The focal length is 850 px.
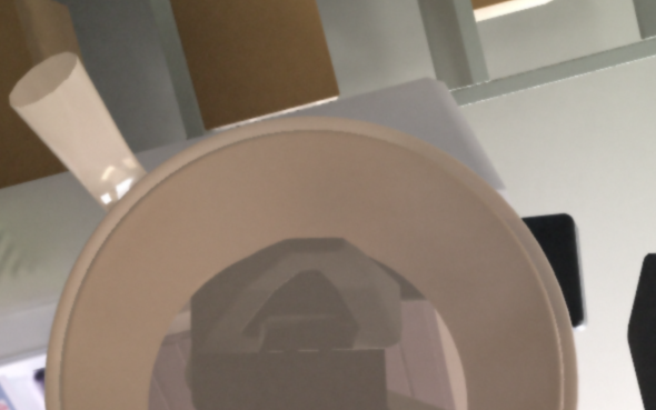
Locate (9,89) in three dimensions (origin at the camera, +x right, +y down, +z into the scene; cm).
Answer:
(-66.1, -24.0, 176.1)

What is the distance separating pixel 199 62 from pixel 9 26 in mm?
394

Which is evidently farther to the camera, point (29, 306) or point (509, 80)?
point (509, 80)

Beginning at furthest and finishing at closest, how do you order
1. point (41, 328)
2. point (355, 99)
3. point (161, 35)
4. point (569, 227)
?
point (161, 35), point (355, 99), point (41, 328), point (569, 227)

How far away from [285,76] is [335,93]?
0.112 metres

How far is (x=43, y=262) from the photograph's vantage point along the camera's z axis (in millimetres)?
1342

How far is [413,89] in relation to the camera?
5.089 ft

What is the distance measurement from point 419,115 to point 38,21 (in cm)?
92.5

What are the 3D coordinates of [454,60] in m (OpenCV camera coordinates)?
(0.284, -0.325, 1.908)

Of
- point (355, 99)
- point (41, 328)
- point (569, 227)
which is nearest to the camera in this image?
point (569, 227)

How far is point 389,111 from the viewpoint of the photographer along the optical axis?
59.05 inches

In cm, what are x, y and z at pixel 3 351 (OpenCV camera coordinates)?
(-46.9, 21.3, 123.1)

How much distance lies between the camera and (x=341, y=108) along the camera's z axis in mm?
1554

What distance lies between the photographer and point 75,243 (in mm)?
1369

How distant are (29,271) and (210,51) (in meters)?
0.658

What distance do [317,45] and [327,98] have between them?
0.113m

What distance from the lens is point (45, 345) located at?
1.228 metres

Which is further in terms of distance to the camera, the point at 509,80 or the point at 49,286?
the point at 509,80

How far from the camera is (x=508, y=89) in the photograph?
1844 mm

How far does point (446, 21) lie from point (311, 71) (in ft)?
1.097

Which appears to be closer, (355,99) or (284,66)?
(355,99)

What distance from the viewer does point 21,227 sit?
145.6 cm

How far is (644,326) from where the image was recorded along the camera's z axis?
0.110m
